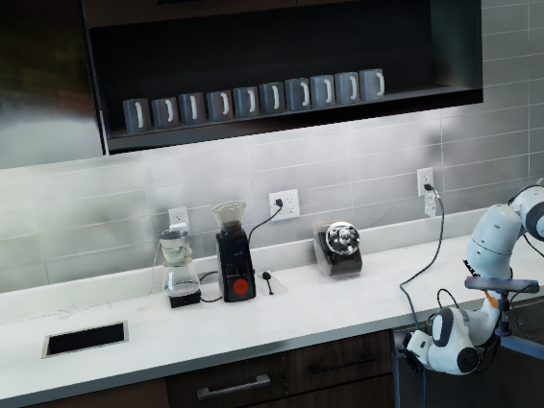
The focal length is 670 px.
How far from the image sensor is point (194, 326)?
2254 mm

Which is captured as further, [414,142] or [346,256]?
[414,142]

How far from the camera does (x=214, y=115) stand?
2221 millimetres

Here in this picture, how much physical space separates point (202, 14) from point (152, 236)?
886 millimetres

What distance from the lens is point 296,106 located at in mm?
2282

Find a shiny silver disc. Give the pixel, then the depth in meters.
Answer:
(338, 243), 2.494 meters

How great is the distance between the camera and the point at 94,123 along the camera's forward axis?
2.058 m

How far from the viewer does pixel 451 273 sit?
2.487 metres

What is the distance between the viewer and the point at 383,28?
8.425 ft

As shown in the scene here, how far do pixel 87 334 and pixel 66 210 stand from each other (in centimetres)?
45.7

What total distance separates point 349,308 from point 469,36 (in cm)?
104.0

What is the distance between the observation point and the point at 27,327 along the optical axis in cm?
238.2

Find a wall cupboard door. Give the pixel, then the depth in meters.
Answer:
(39, 95), 2.002 meters

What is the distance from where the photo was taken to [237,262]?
239.0cm

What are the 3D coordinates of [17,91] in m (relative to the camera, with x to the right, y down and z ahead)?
(-0.758, -0.335, 1.985)

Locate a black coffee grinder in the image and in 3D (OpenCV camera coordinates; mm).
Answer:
[236, 267], at (-125, 226, 2393)

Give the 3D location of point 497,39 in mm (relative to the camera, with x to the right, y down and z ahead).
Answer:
(908, -663, 2716)

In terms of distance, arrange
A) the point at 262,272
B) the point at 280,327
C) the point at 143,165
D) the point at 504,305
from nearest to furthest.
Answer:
the point at 504,305 → the point at 280,327 → the point at 143,165 → the point at 262,272

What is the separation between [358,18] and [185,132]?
0.859m

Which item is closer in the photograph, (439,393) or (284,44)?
(439,393)
